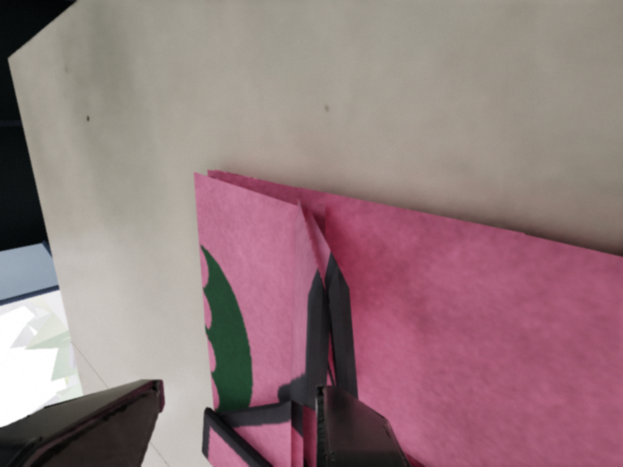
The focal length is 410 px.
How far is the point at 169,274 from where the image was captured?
285 mm

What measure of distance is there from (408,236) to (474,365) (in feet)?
0.131

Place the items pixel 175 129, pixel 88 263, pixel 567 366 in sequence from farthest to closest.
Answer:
1. pixel 88 263
2. pixel 175 129
3. pixel 567 366

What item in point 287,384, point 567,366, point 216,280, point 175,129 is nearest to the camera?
point 567,366

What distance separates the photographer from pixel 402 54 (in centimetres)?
12.0

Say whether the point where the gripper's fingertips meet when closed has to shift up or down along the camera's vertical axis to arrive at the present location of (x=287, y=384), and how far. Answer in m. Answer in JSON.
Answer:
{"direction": "down", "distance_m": 0.034}

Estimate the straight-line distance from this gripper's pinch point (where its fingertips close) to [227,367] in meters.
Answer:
0.147

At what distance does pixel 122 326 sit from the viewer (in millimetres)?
403

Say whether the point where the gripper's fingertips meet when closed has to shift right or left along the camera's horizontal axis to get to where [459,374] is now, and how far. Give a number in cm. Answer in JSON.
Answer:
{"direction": "right", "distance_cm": 5.5}

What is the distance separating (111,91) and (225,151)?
0.147 m

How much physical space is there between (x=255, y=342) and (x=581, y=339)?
126 mm

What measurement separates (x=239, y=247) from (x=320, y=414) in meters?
0.124

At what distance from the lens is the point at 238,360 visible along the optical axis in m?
0.198

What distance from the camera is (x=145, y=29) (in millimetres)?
233

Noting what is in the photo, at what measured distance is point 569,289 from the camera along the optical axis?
9.2 cm

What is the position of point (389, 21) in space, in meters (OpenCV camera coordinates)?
(0.023, -0.062, 0.121)

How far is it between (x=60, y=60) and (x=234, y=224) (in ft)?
0.998

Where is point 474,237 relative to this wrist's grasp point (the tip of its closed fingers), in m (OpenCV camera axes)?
(0.055, -0.027, 0.036)

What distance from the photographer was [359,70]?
132 millimetres

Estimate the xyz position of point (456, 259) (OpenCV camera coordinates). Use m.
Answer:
(0.039, 0.007, 0.111)

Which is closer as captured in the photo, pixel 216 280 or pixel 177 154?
pixel 216 280

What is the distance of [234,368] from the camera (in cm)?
20.3

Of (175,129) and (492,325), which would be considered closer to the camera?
(492,325)

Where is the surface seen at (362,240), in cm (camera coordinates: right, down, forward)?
(1.7, 0.2, 13.5)

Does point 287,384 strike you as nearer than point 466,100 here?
No

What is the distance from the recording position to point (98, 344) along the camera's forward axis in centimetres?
49.7

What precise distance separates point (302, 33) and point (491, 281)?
0.105 metres
